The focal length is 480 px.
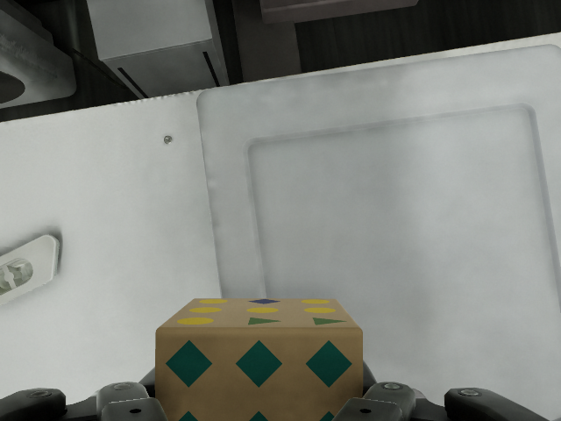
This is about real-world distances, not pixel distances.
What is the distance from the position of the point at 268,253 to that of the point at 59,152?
26.1 centimetres

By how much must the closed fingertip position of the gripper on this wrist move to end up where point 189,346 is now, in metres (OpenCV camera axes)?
(-0.019, -0.024, -0.041)

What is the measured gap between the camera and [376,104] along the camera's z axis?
22.7cm

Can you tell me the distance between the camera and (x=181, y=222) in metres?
0.398

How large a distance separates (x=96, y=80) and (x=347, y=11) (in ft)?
2.248

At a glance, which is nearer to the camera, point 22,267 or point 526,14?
point 22,267

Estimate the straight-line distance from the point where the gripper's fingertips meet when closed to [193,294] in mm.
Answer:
233

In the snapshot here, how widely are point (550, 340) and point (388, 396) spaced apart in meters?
0.149

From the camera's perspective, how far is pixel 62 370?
0.393m

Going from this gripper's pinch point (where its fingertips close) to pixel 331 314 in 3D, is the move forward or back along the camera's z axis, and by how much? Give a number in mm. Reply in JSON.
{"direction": "back", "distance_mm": 20}

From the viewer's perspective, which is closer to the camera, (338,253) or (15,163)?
(338,253)

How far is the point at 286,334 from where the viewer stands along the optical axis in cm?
13.1

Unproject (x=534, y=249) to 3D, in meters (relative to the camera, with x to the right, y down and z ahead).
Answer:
(0.121, 0.019, 0.226)

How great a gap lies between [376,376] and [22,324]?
311mm

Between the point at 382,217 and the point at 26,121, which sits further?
the point at 26,121

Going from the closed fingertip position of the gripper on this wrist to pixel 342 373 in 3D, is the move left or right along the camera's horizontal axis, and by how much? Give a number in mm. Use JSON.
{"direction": "right", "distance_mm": 23}

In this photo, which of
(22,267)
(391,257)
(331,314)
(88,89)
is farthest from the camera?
(88,89)

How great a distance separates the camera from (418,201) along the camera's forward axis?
22.7 centimetres

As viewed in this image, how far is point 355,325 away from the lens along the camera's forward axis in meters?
0.134

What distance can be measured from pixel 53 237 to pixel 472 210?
316mm

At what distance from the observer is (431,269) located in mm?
226

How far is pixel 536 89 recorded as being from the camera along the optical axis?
0.227 meters

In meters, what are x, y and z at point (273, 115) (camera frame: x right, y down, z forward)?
(-0.004, -0.045, 0.227)

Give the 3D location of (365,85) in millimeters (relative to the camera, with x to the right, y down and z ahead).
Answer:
(41, -60, 228)

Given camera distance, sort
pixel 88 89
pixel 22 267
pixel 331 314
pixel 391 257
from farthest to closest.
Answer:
1. pixel 88 89
2. pixel 22 267
3. pixel 391 257
4. pixel 331 314

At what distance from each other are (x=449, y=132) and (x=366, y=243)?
0.218 ft

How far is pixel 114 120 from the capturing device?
40.2cm
